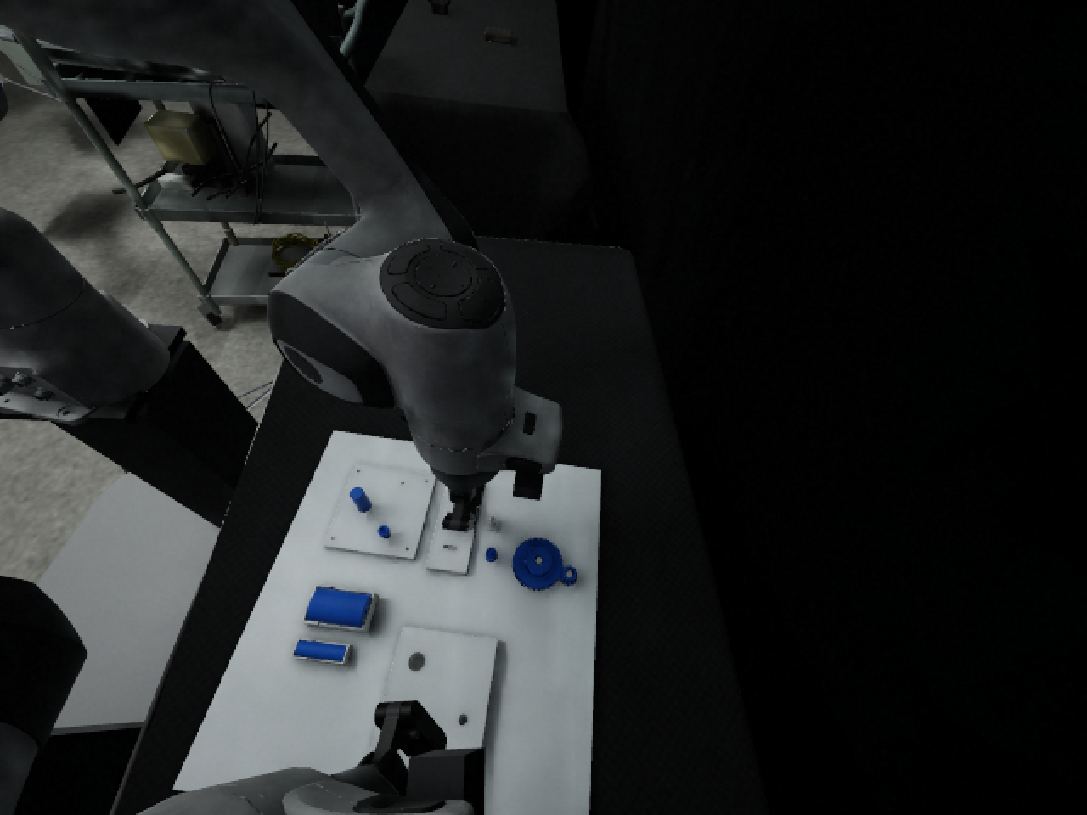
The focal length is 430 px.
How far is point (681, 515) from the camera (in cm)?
59.6
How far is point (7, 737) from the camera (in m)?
0.144
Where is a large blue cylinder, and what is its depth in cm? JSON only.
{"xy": [352, 605], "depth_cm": 45.7}
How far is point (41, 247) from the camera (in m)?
0.468
